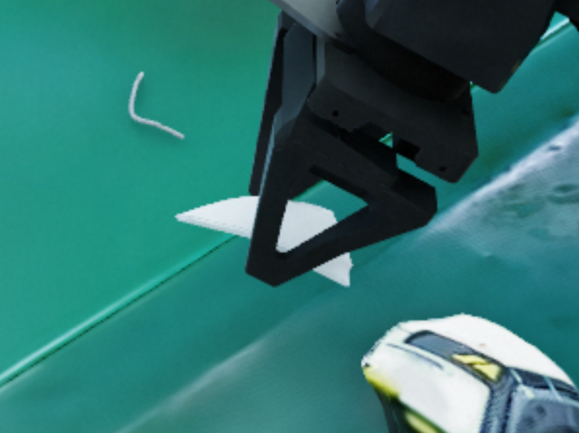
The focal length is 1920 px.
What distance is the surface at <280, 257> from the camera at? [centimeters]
73.9 cm

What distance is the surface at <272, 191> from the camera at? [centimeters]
70.8 cm

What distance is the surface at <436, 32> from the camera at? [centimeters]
67.2 cm

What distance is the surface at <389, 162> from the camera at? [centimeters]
70.0 cm

